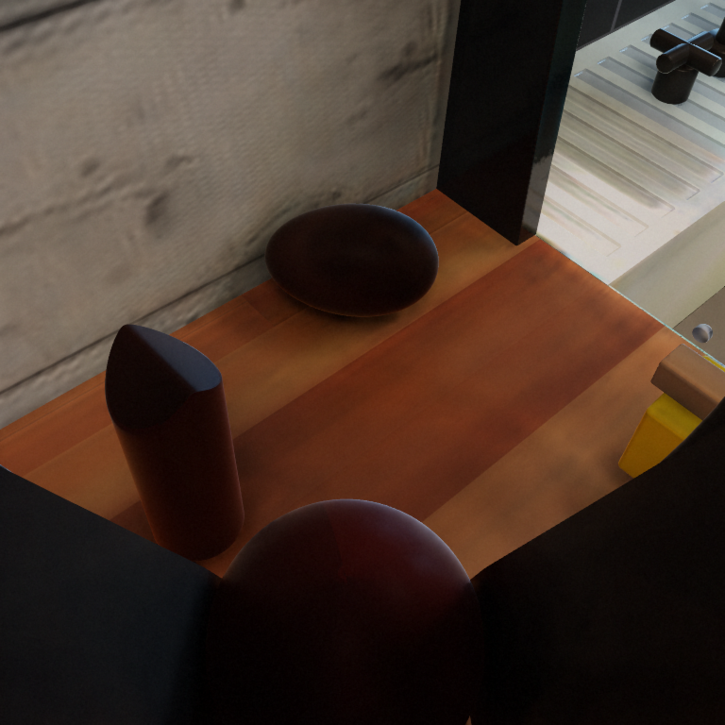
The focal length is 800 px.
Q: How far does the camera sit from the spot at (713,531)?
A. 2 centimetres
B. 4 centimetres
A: B
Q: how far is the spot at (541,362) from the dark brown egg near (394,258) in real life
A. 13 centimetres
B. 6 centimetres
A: B
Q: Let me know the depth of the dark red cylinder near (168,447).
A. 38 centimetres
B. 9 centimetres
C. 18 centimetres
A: C
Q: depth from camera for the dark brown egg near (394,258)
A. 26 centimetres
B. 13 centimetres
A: A
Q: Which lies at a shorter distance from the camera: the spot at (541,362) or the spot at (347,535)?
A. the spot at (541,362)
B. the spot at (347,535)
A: B
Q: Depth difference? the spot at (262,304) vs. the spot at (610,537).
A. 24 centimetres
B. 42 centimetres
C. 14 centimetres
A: A
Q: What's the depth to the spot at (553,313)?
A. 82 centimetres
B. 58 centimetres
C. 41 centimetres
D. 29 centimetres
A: D
